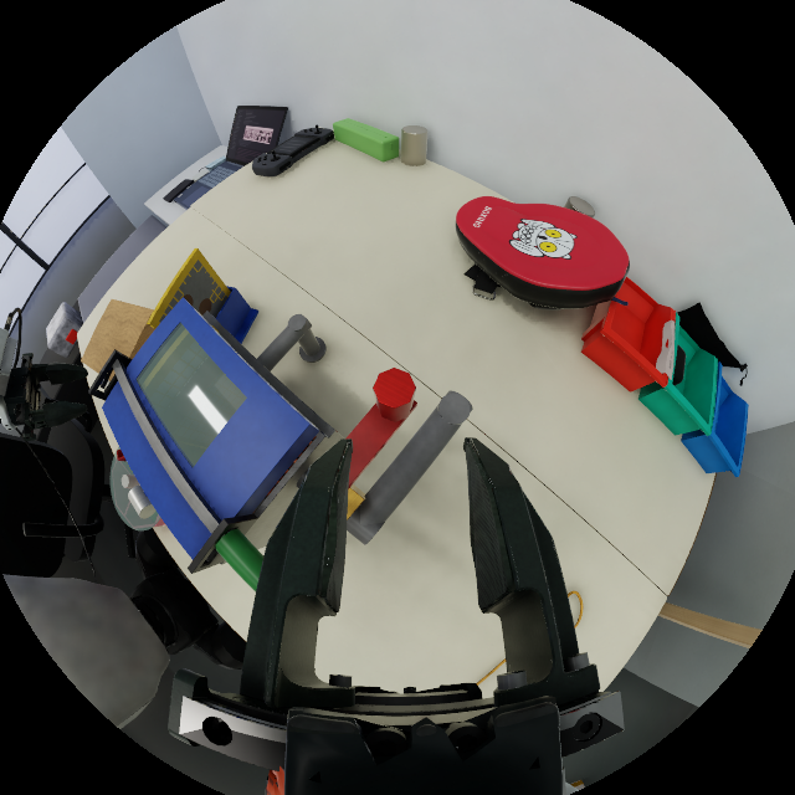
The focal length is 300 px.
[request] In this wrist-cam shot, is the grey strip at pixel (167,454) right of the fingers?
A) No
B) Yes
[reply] A
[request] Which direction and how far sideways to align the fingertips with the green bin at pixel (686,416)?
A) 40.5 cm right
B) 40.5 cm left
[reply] A
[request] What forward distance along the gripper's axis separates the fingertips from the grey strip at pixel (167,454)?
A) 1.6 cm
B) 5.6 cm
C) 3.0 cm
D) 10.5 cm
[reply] A
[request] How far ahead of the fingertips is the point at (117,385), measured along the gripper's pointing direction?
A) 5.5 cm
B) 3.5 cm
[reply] A
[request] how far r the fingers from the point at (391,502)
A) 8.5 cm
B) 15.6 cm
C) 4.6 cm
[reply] A
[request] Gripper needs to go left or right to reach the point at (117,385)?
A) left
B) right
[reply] A
